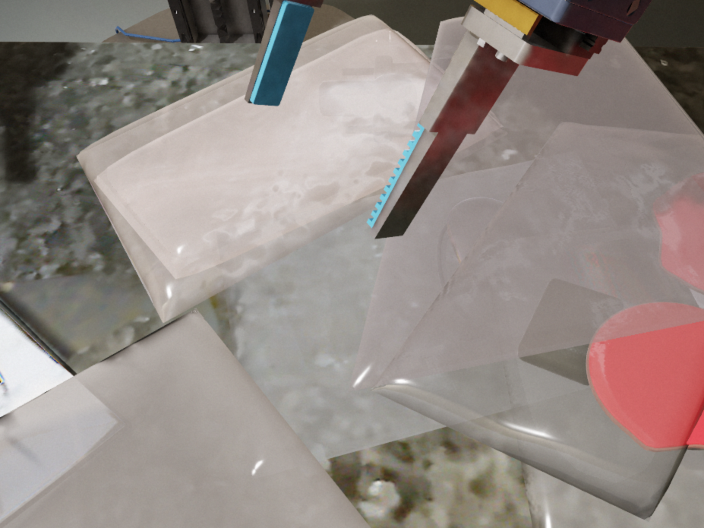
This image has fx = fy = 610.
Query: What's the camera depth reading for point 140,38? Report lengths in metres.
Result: Around 1.096 metres
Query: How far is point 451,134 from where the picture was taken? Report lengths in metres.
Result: Around 0.218 metres
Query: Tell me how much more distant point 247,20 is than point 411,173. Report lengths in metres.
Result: Around 0.752 metres
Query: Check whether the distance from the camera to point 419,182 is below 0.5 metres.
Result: Yes
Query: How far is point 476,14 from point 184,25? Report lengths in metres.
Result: Around 0.870 metres
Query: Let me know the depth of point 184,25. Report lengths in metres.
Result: Around 0.947 metres
